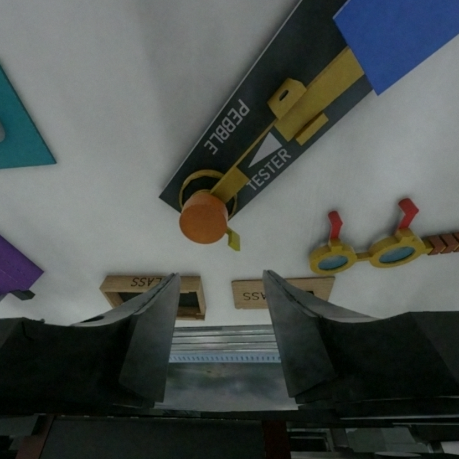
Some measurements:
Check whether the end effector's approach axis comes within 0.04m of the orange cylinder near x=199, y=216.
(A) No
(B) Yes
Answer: (B)
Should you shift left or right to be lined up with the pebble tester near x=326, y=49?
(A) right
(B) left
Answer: (A)
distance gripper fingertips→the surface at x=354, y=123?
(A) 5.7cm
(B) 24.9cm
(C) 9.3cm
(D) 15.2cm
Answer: (D)
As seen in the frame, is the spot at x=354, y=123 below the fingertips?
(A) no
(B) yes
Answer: (A)
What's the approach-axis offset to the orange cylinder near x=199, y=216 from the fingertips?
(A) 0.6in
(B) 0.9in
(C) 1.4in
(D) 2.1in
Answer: (C)
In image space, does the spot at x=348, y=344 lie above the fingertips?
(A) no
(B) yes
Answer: (A)
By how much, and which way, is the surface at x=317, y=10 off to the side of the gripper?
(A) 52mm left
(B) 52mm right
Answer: (B)
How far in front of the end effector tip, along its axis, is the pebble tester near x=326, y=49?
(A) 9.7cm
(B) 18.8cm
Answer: (A)
